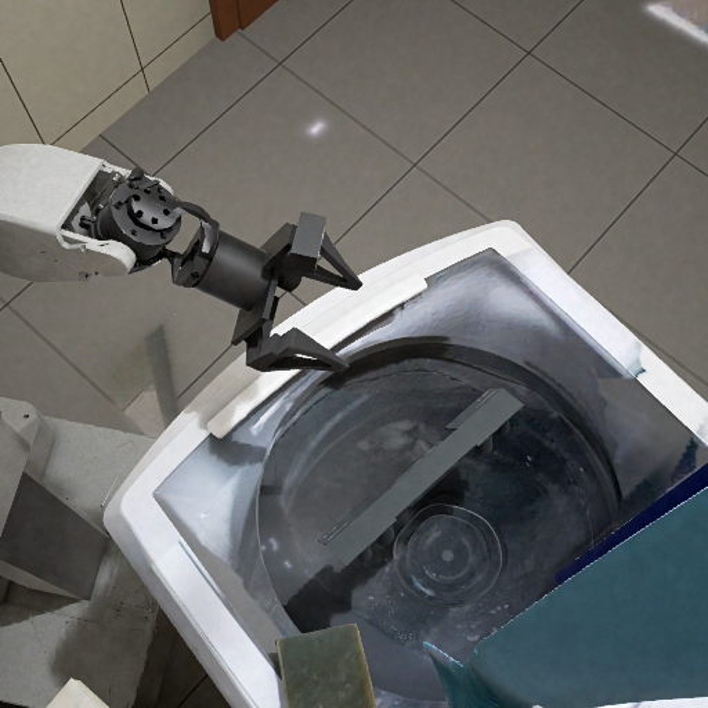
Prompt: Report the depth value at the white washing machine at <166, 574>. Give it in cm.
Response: Roughly 94 cm from the viewpoint.

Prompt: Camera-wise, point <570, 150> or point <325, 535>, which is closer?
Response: Point <325, 535>, it seems.

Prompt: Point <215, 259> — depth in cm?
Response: I'd say 80 cm.

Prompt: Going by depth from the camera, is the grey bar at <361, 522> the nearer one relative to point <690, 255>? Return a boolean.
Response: true

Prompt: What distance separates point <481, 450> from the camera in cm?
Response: Roughly 96 cm from the viewpoint.

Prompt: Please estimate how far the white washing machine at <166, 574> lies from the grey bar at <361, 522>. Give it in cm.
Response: About 20 cm apart.

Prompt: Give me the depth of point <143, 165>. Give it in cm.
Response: Looks like 226 cm.

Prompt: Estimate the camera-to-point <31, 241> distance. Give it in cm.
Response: I'd estimate 79 cm.

